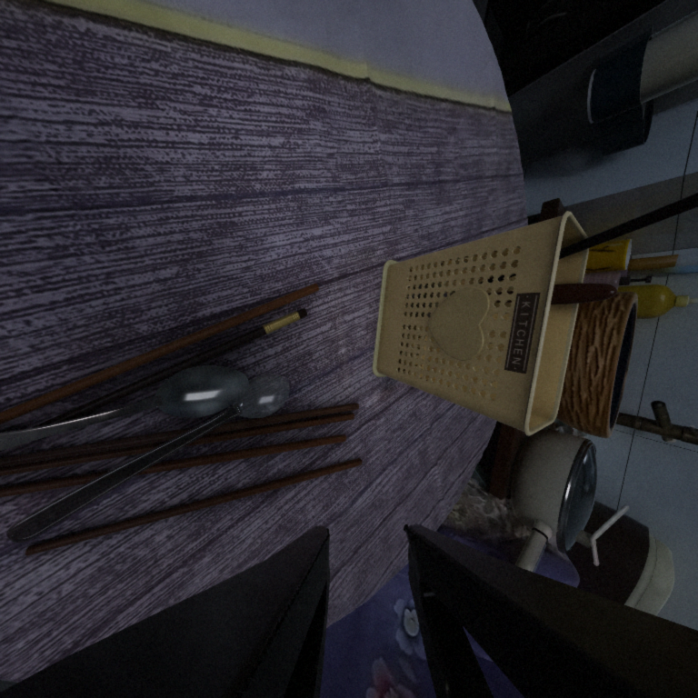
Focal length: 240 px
Which object has the greater depth, pixel <475, 92> or the brown chopstick located at <199, 460>? Answer: pixel <475, 92>
Can you see whether the cookware located at <579, 505> or the translucent spoon located at <263, 388> is farther from the camera? Answer: the cookware
What's the range from the camera to the cream plastic utensil holder located at <528, 373>, in centimetres? Round it. Spell it out. Answer: sixteen centimetres
Depth ordering question: pixel <318, 83> in front of the cooking pan located at <553, 455> relative to the camera? True or false? Answer: true
So which is further, the oval bowl metal spoon located at <172, 396> or pixel <617, 556>? Answer: pixel <617, 556>
From the camera, how far is pixel <329, 244>, in centimetres? Round it. Spell it out. Answer: twenty-three centimetres
Distance of pixel <82, 442> from the lens, in centimetres? Round it. Spell it out. Answer: fourteen centimetres
